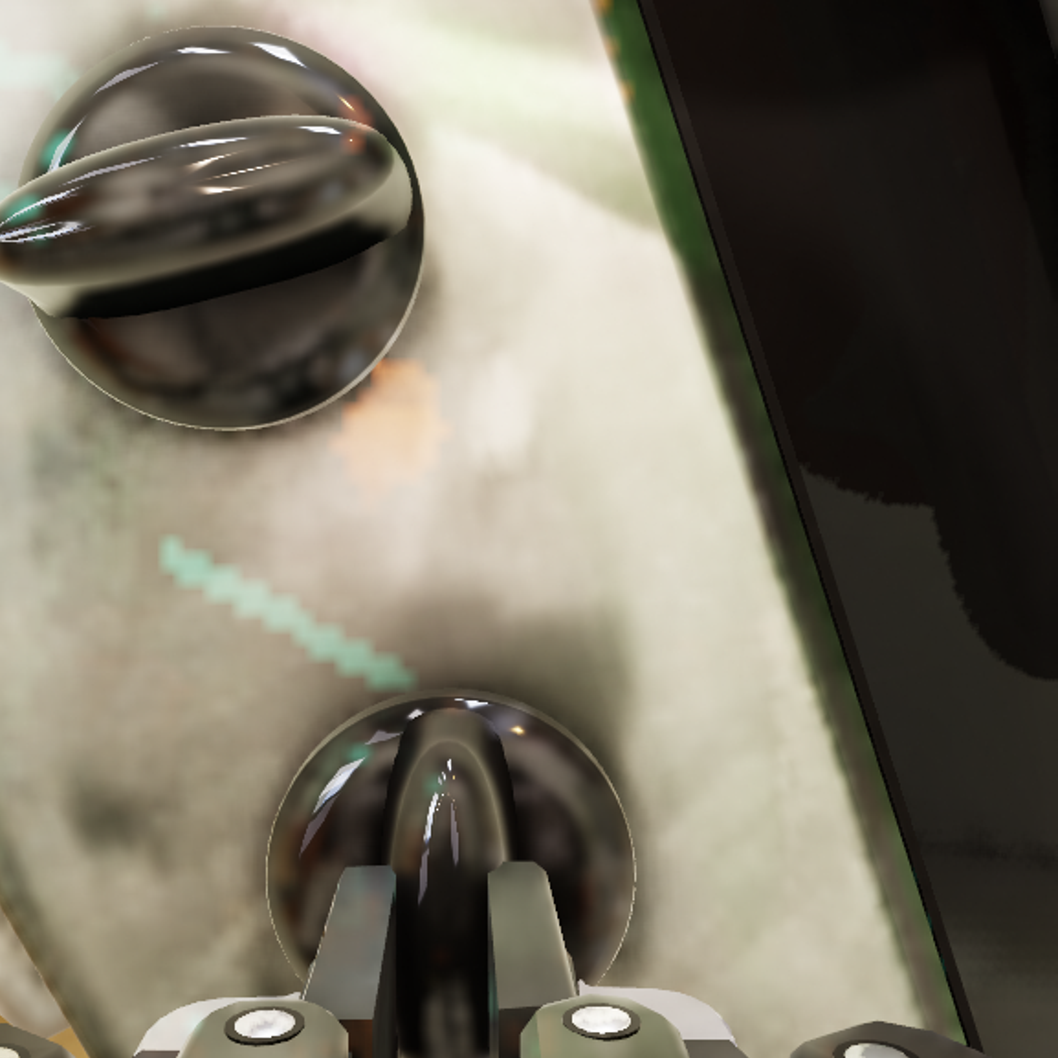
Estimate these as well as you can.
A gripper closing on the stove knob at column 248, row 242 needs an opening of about 0.046 meters.
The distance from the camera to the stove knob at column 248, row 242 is 0.122 meters.
